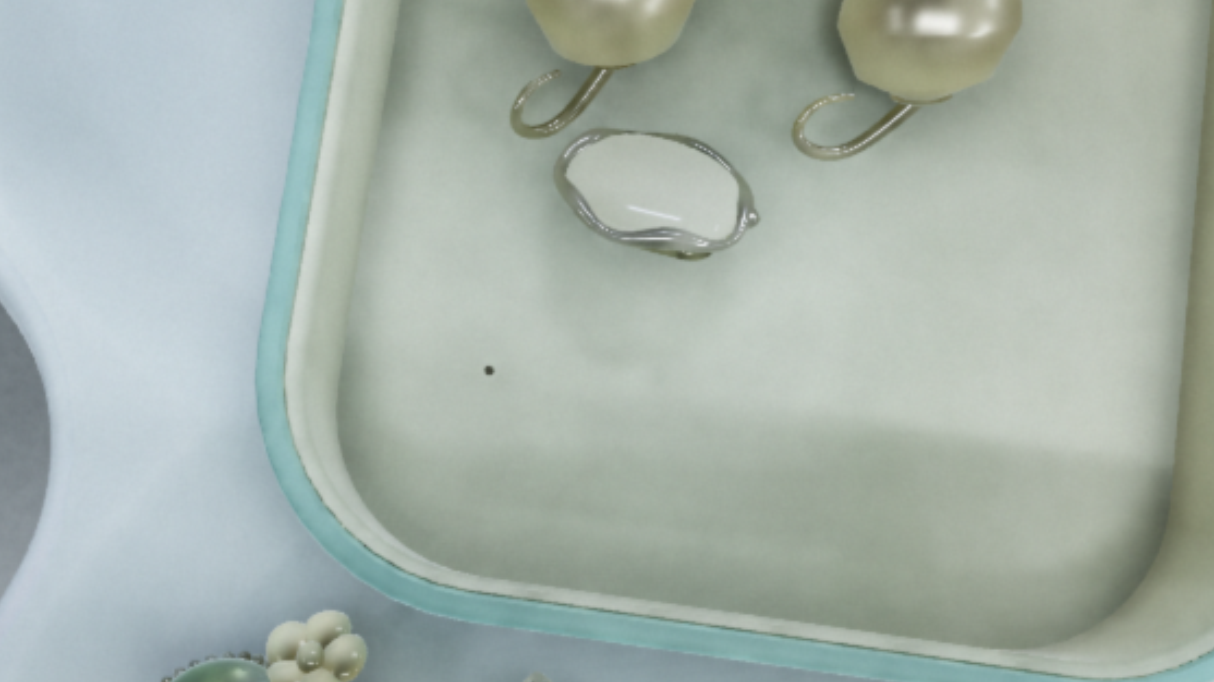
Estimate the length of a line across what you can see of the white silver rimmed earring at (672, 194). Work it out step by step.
True size ≈ 2.4 cm
Endpoints: (553, 166), (760, 216)
Size in pixels = √((760 − 553)² + (216 − 166)²) = 213 px
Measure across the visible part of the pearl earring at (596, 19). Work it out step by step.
True size ≈ 1.7 cm
Endpoints: (531, 12), (681, 29)
Size in pixels = √((681 − 531)² + (29 − 12)²) = 151 px
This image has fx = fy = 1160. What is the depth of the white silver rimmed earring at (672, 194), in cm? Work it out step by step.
Distance from the camera = focal length × true size ÷ size in pixels = 1160 × 2.4 ÷ 213 = 13.1 cm
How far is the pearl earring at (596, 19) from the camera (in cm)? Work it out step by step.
Distance from the camera = focal length × true size ÷ size in pixels = 1160 × 1.7 ÷ 151 = 13.1 cm
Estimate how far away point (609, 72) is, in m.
0.139
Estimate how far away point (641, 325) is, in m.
0.138
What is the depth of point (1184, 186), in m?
0.140
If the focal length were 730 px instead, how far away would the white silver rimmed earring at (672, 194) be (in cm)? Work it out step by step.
Distance from the camera = focal length × true size ÷ size in pixels = 730 × 2.4 ÷ 213 = 8.2 cm
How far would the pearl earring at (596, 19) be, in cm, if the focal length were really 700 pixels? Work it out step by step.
Distance from the camera = focal length × true size ÷ size in pixels = 700 × 1.7 ÷ 151 = 7.9 cm
